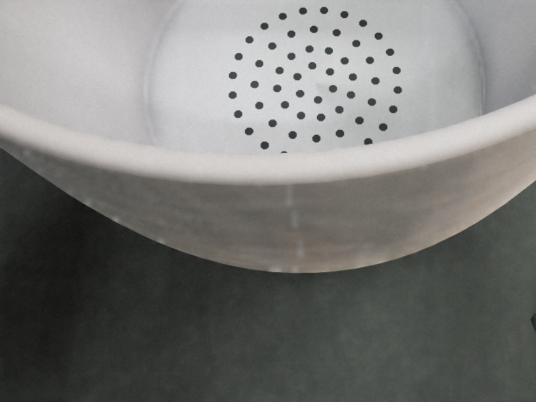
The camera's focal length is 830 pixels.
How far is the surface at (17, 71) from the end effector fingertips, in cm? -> 6.6
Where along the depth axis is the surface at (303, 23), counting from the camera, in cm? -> 19.9
